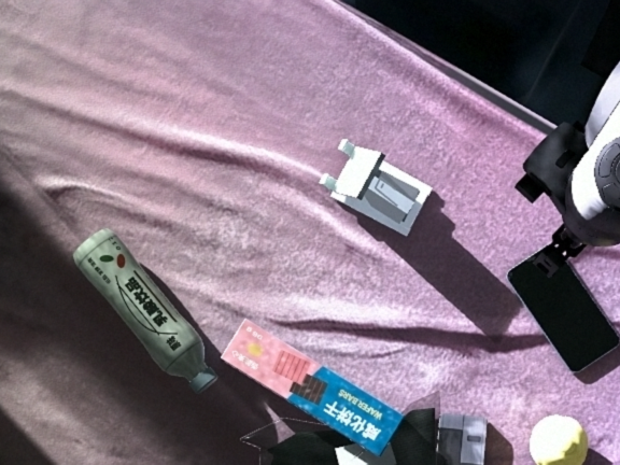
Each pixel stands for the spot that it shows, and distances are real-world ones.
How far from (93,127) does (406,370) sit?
48.9 centimetres

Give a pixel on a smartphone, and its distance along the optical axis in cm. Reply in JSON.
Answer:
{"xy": [580, 338], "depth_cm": 213.8}

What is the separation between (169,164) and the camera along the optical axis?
2196 millimetres

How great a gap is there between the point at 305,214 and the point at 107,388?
0.320 meters

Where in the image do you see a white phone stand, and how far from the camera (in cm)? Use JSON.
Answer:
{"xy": [386, 182], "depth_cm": 214.1}

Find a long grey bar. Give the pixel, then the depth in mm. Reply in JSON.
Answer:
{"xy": [465, 450], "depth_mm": 2113}

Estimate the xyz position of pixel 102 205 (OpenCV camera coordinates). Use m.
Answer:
(-0.255, -0.034, 2.191)

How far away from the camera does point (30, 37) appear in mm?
2226

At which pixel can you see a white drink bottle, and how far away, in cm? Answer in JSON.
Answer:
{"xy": [143, 308], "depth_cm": 211.0}

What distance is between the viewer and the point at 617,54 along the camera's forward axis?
8.002ft

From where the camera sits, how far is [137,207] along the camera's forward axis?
7.182ft

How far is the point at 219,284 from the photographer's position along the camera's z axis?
2171 millimetres

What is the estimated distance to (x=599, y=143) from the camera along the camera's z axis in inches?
65.15

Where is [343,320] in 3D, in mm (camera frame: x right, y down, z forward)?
(41, 106, 2160)

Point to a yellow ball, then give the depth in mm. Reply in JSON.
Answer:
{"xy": [558, 441], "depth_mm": 2060}

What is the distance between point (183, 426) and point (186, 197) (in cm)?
28.0

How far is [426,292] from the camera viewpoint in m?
2.161

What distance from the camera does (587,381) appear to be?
213.9cm

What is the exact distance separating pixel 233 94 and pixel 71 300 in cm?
32.3
